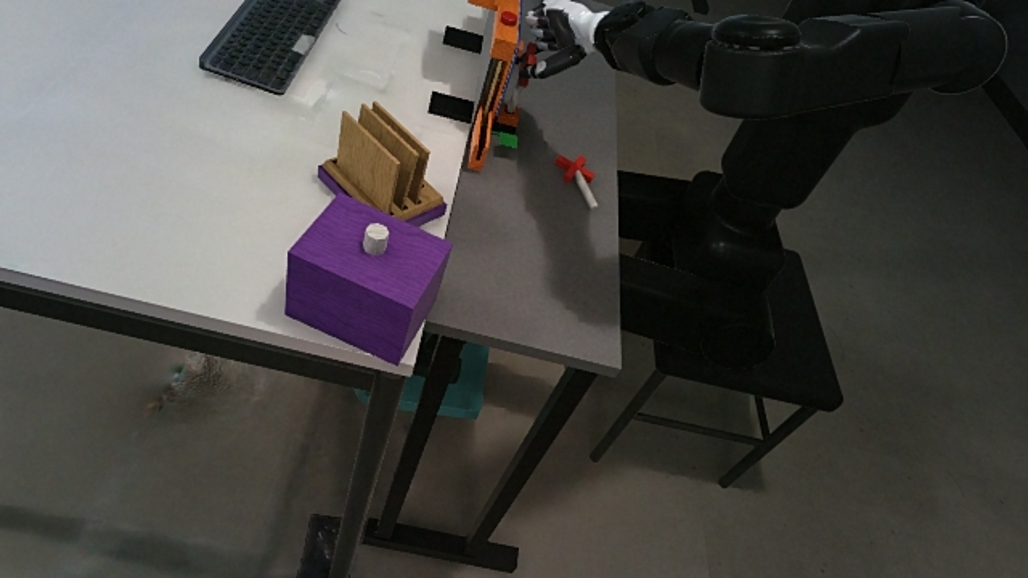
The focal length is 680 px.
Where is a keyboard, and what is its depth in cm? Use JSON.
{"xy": [281, 34], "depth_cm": 107.8}
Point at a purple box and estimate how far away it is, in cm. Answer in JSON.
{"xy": [334, 276], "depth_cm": 68.5}
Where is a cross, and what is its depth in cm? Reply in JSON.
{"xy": [571, 166], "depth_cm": 106.5}
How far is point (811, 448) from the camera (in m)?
1.850
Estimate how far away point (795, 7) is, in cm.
102.7
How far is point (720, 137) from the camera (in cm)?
279.0
